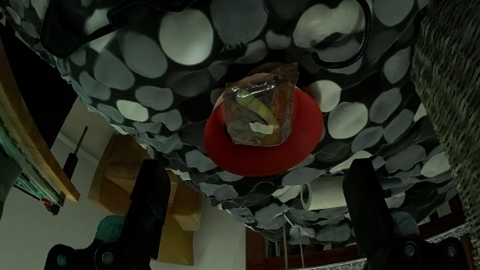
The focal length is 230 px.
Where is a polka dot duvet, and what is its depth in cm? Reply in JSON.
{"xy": [170, 139], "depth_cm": 29.9}
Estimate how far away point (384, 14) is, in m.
0.164
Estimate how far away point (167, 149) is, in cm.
30.8
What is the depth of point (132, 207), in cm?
7.0
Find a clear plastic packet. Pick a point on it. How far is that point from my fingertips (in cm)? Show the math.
Where the fingertips would meet: pixel (257, 153), depth ≈ 10.3 cm
Clear plastic packet: pixel (270, 99), depth ≈ 17.0 cm
Forward = object depth - fingertip depth = 17.0 - 10.3 = 6.7 cm
Right of the fingertips ≈ 1.2 cm
Down from the fingertips ≈ -2.6 cm
Distance = √(forward² + right² + down²) = √(6.7² + 1.2² + (-2.6)²) = 7.3 cm
